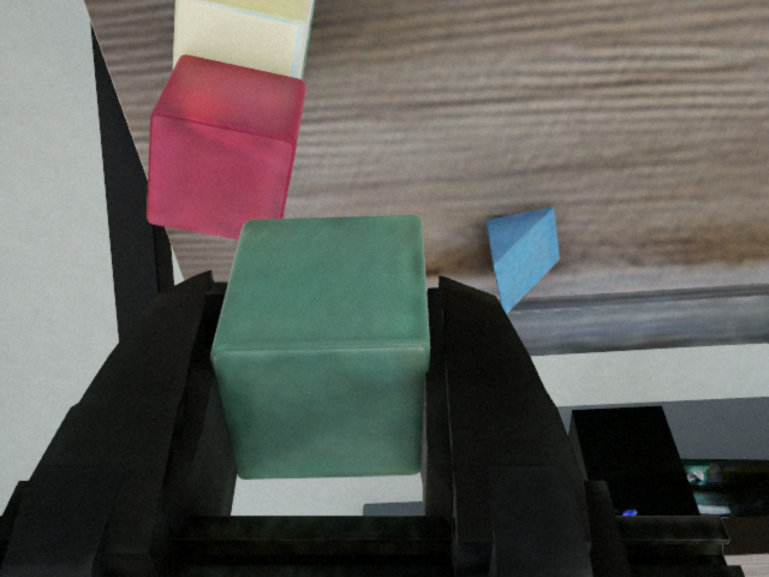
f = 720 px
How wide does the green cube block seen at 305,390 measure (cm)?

2.9 centimeters.

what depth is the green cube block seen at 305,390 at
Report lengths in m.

0.100 meters.

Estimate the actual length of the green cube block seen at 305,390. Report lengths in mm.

41 millimeters.

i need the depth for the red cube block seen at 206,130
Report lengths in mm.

147 millimeters.

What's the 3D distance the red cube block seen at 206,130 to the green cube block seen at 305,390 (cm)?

7.1 centimeters.

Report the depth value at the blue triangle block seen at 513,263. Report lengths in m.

0.294 meters.

